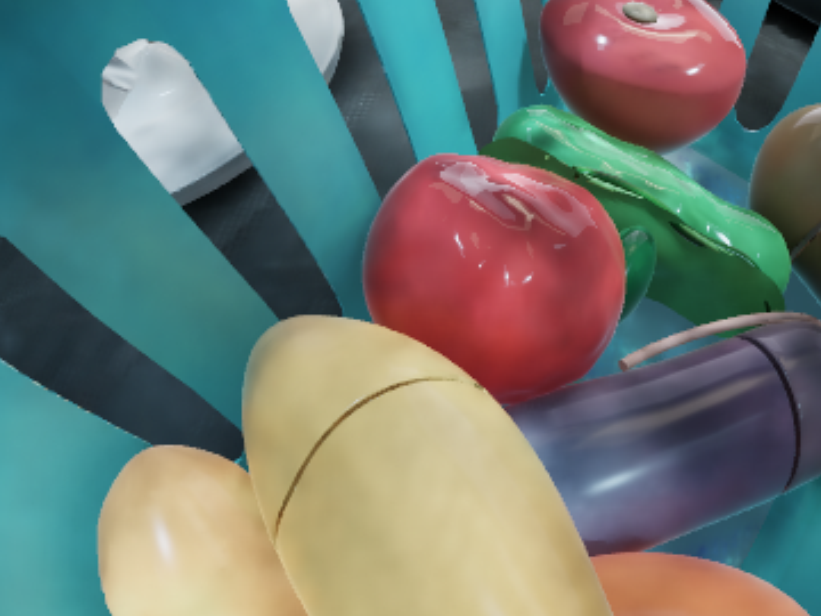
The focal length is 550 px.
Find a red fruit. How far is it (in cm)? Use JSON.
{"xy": [486, 231], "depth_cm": 7.6}
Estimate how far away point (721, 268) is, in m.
0.091
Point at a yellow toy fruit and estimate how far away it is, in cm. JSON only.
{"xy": [416, 541], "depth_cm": 4.4}
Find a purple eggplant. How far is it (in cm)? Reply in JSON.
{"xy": [735, 450], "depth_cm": 6.9}
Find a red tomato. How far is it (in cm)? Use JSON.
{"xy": [626, 74], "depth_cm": 9.7}
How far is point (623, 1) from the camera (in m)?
0.101
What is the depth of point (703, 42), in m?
0.090
